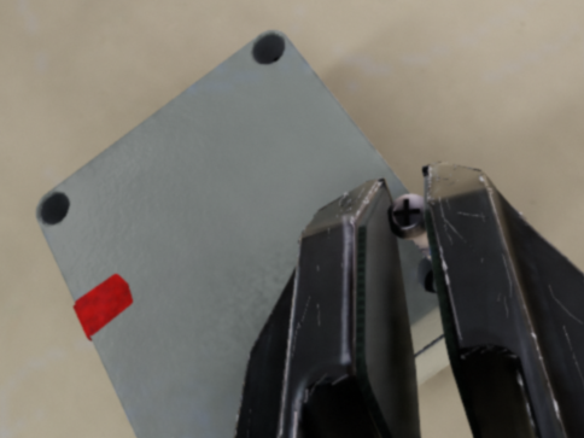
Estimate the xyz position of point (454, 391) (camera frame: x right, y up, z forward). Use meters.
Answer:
(0.044, -0.046, 0.175)

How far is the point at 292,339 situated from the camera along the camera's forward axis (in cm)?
6.9

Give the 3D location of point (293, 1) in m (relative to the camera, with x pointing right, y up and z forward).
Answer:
(0.001, 0.077, 0.236)

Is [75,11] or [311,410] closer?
[311,410]

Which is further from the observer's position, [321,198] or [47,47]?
[47,47]

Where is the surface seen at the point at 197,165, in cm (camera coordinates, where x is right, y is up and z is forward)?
(-2.1, 1.2, 15.2)

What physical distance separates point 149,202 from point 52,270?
3.75 inches

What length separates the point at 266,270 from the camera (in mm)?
138

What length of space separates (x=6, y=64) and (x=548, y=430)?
10.64 inches

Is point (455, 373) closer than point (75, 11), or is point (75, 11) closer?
point (455, 373)

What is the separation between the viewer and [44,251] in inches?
9.31

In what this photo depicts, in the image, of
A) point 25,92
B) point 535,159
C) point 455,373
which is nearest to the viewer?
point 455,373

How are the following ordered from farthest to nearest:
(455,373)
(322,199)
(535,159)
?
(535,159) > (322,199) > (455,373)

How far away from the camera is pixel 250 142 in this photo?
0.15 m

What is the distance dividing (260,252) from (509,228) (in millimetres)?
69

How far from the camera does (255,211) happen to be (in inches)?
5.65

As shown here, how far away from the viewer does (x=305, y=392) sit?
2.46 inches

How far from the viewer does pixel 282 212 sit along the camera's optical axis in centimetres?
14.1

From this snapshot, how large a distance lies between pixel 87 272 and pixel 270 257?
44mm

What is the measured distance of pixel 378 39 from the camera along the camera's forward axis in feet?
0.72

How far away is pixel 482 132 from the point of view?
19.6cm

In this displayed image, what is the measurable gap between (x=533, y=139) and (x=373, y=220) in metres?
0.12
